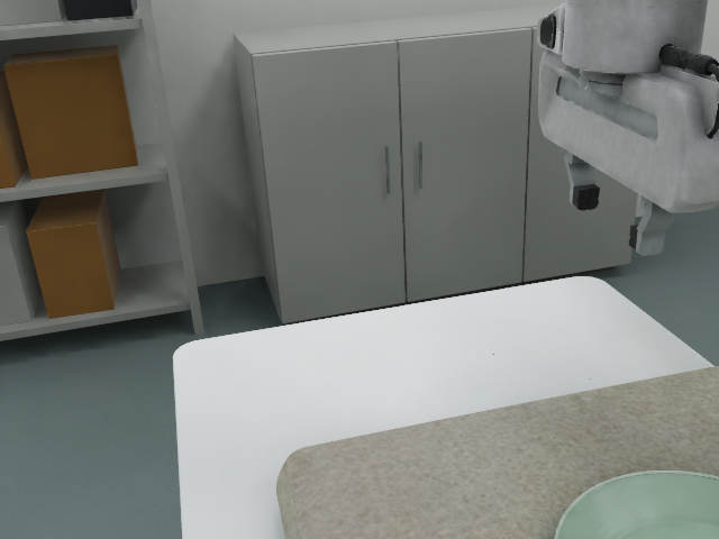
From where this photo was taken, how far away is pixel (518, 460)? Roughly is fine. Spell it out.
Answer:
Fifty-eight centimetres
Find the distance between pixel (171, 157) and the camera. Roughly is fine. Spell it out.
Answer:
Two hundred thirteen centimetres
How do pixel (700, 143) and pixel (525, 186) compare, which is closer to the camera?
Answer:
Pixel (700, 143)
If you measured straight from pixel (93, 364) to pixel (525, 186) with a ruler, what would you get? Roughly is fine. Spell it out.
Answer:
One hundred forty-one centimetres
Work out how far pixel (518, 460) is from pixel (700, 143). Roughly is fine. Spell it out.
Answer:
Twenty-seven centimetres
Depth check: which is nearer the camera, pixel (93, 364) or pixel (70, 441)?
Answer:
Pixel (70, 441)
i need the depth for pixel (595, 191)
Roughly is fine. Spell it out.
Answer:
Fifty-nine centimetres
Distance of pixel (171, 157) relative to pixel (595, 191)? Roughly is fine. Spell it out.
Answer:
One hundred seventy-one centimetres
